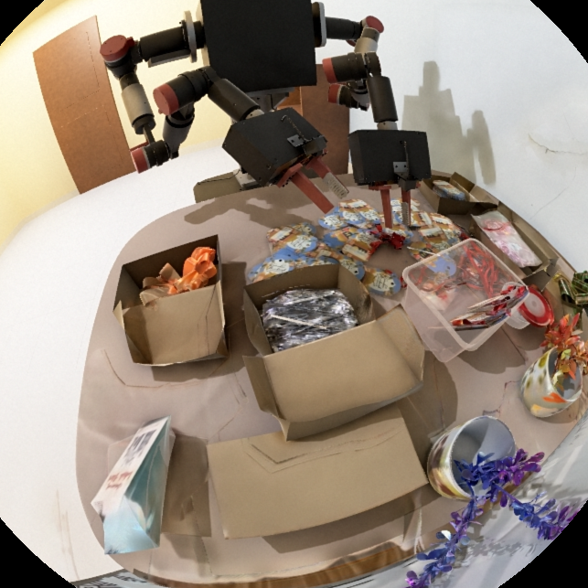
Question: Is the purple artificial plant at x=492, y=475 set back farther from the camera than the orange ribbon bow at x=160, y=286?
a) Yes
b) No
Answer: b)

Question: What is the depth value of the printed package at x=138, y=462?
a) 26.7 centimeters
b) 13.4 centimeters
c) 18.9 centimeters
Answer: c)

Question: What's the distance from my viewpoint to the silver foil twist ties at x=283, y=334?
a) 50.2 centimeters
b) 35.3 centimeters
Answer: b)

